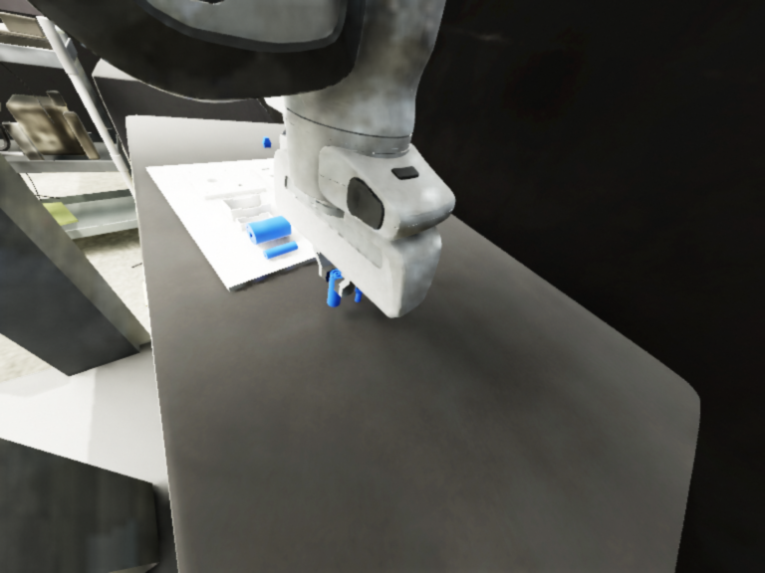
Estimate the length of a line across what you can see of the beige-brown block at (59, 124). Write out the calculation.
Physical size ≈ 21.9 cm
Edge pixels: (33, 143), (75, 113)
Size in the image = sqrt((75 - 33)^2 + (143 - 113)^2) = 52 px
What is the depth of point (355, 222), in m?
0.166
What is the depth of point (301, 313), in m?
0.310
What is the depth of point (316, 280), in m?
0.358
